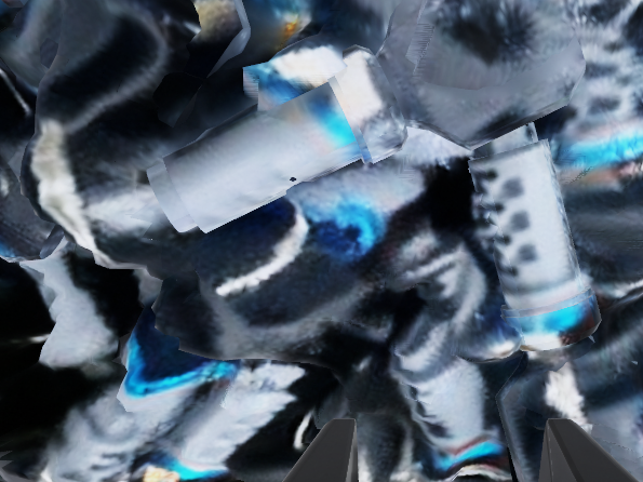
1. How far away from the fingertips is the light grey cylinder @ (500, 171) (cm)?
5
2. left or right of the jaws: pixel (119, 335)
left
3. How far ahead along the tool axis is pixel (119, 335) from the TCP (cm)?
5
